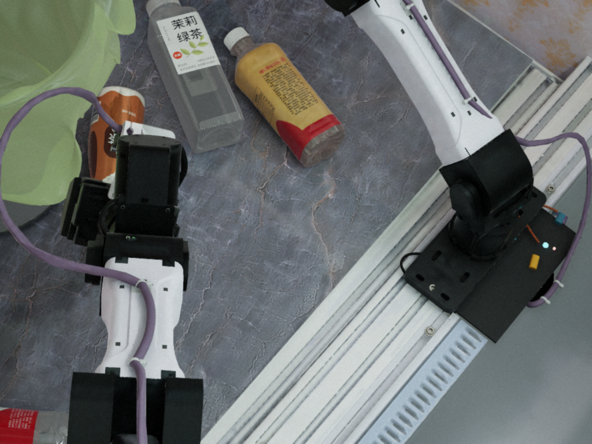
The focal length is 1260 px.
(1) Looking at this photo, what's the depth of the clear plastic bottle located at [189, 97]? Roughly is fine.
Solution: Looks like 5 ft.
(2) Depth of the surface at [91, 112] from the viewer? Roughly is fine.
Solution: The depth is 5 ft.
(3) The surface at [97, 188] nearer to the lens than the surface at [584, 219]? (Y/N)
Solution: Y
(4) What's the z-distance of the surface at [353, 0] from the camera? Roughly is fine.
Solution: It's 4 ft away.
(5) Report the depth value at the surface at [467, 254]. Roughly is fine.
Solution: 5 ft or so.
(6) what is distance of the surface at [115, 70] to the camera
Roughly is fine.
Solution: 5 ft or so.
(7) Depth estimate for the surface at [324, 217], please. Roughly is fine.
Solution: Its depth is about 5 ft.
